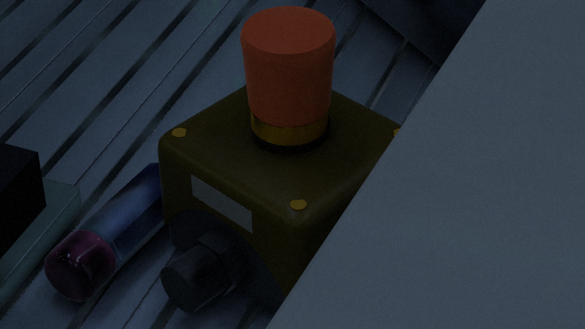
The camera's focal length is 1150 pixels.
Answer this for the image: pixel [537, 309] closer to the camera than pixel [86, 192]? Yes or no? yes
which one is more distant pixel [24, 205] or pixel [63, 182]
Tell me briefly. Pixel [63, 182], it's more distant.
From this vantage point, how far off is pixel [550, 43]? Tell me briefly. 324 mm from the camera.
Compute the depth of pixel [520, 175] in camera coordinates. Tell me briefly. Pixel [520, 175] sits about 277 mm away.
